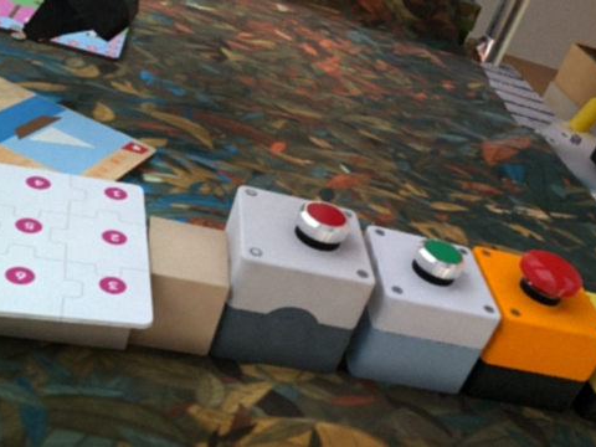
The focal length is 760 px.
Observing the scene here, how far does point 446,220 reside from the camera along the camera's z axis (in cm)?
64.6

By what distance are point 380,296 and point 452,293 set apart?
4.5 cm

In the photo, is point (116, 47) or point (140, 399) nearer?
point (140, 399)

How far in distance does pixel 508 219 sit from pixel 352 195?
0.160 meters

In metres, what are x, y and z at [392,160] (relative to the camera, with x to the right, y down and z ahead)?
(0.090, -0.060, 0.718)

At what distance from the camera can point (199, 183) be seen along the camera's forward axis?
1.871 feet

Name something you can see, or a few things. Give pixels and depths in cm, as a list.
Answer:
- orange red button box (563,347): 44.1 cm
- grey red button box (306,256): 40.4 cm
- white numbered puzzle board (29,242): 36.9 cm

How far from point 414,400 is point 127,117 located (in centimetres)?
33.3

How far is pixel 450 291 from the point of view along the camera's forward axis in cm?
43.4

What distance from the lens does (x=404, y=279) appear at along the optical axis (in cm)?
42.9

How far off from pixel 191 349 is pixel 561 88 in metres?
1.419

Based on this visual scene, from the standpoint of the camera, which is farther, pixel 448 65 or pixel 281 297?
pixel 448 65

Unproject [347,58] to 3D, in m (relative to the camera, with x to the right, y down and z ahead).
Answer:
(0.060, -0.202, 0.931)

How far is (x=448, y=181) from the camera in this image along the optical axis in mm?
718

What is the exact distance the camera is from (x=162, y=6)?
86.9 centimetres

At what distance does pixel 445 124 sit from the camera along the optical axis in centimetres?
83.9

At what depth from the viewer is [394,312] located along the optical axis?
41.6 cm

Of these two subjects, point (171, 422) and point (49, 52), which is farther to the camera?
point (49, 52)
